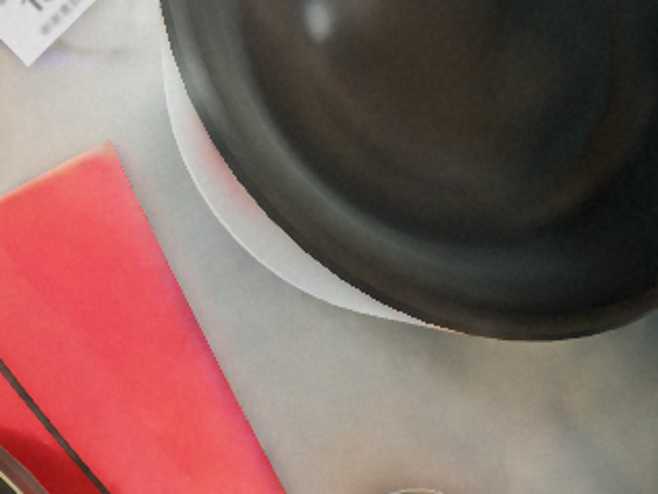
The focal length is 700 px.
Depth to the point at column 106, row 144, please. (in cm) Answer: Roughly 29.7 cm.
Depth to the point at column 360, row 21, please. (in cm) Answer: Roughly 21.7 cm.
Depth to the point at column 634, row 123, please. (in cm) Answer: Roughly 23.0 cm.
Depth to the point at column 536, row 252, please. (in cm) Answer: Roughly 20.9 cm.
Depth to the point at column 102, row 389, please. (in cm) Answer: Roughly 29.8 cm.
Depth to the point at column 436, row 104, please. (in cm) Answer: Roughly 22.1 cm.
